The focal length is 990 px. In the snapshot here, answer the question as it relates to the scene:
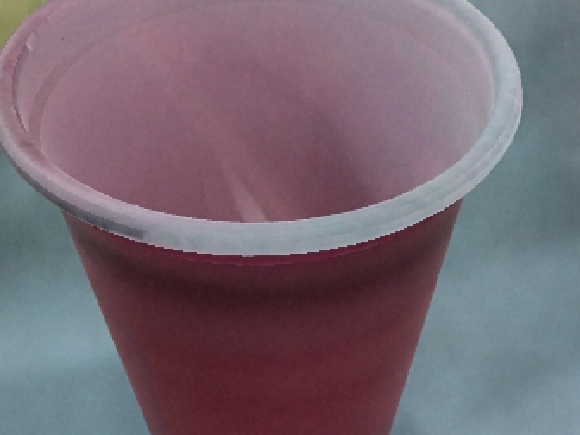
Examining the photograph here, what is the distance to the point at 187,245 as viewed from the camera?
116 mm

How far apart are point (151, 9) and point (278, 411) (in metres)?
0.07

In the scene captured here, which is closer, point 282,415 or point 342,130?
point 282,415

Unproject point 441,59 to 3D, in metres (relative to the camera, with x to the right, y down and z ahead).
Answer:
(0.024, -0.026, 0.159)

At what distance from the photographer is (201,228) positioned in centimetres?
11.6

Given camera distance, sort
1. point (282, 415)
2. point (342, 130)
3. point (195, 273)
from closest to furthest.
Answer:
point (195, 273), point (282, 415), point (342, 130)

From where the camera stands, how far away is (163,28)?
169 millimetres

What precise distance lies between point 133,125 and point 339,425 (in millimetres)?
62

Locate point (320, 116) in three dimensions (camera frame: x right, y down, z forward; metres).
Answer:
(0.006, -0.019, 0.183)

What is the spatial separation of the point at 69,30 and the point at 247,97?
0.04 meters

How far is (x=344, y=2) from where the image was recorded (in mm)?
170

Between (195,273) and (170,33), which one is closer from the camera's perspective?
(195,273)

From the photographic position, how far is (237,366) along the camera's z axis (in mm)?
142

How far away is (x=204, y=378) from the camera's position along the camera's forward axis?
147mm

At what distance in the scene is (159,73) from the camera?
173 mm

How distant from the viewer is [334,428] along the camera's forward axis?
16.0 centimetres

